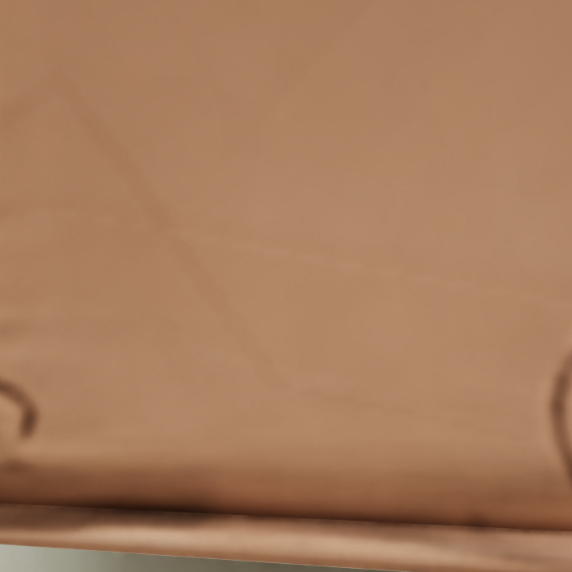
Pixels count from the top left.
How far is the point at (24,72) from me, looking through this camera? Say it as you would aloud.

twelve centimetres

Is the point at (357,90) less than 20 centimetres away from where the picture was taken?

yes

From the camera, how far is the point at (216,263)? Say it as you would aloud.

eleven centimetres

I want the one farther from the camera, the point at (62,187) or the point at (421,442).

the point at (62,187)

